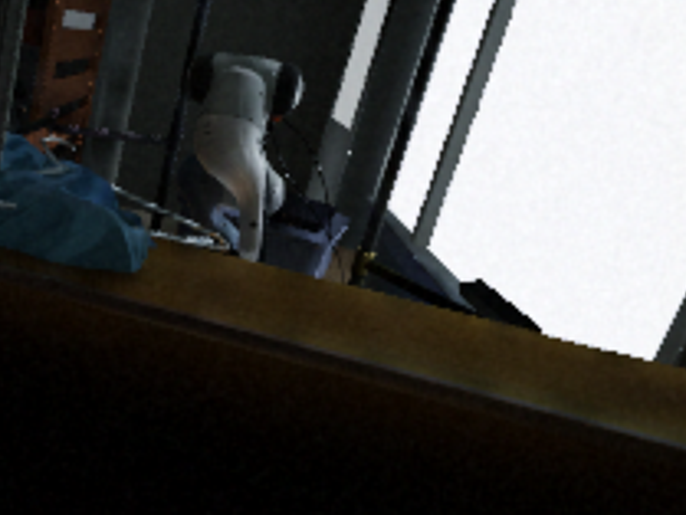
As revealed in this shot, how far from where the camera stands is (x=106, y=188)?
0.753m

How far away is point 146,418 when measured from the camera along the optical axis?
0.685 m

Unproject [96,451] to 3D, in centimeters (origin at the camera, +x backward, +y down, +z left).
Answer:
(-68.9, 22.2, 27.3)

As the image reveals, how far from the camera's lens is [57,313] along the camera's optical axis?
63.1 cm

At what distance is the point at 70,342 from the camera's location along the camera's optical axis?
0.644 m

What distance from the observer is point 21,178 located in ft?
2.192

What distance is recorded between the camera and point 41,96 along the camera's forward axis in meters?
2.163

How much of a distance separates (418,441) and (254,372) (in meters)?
0.167

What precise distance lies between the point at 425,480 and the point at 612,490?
0.512ft

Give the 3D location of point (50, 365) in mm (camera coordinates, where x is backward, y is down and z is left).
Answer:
(-649, 125, 313)

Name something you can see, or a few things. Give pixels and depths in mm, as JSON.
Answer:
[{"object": "blue cloth", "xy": [60, 211], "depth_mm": 648}]

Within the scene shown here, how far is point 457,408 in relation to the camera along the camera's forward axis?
72.6 centimetres

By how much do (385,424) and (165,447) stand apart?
22.3 cm

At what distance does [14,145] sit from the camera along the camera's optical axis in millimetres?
731
